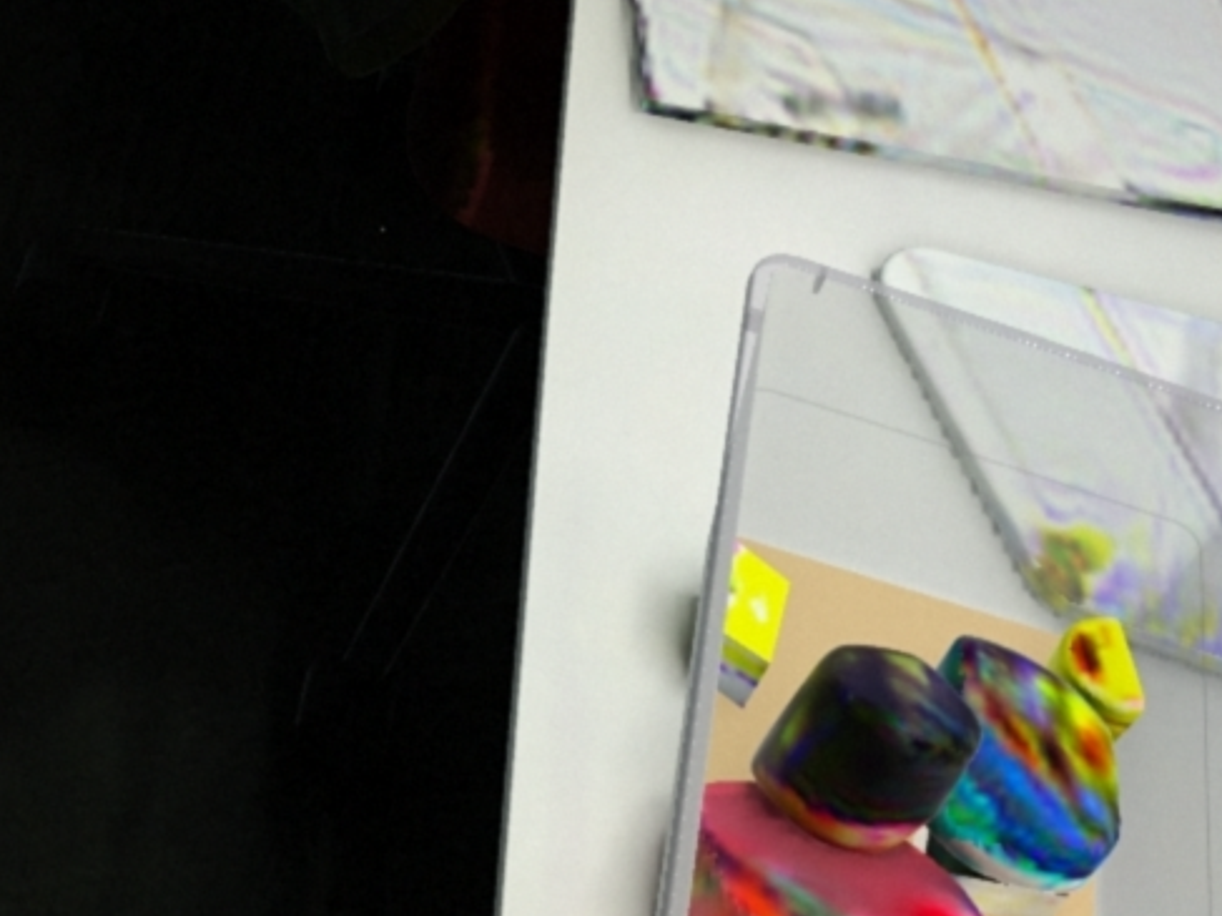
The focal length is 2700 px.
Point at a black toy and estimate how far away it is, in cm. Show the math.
Position in the image: (864, 749)
Opposite edges: (808, 834), (929, 665)
Size in pixels = sqrt((929 - 808)**2 + (834 - 665)**2) = 208 px
True size ~ 6.7 cm
Depth = focal length * true size / size in pixels = 2700 * 6.7 / 208 = 87.0 cm
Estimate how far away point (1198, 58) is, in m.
1.246
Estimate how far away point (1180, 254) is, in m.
1.169
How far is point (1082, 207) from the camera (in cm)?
116.4
